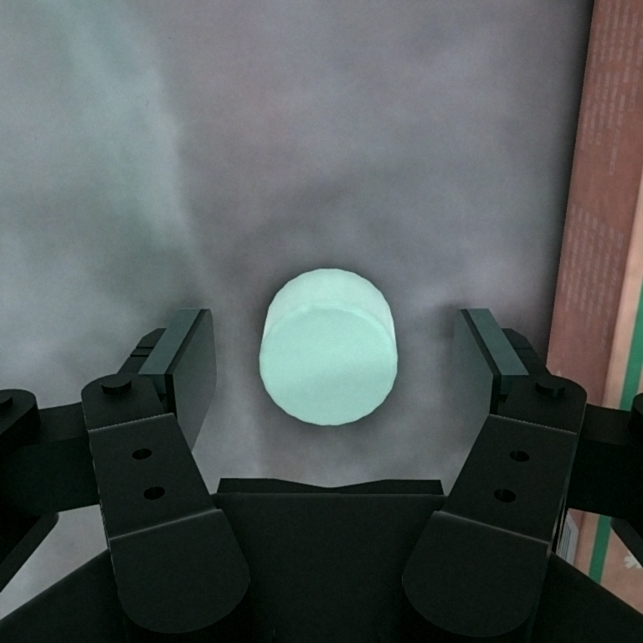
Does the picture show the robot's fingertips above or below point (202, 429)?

above

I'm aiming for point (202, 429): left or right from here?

left

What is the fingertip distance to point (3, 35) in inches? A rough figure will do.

4 inches

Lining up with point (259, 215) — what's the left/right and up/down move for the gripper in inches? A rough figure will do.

left 1 inch and up 1 inch

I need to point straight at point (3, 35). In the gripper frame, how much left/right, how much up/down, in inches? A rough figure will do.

left 3 inches; up 3 inches

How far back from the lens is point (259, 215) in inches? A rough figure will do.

6 inches

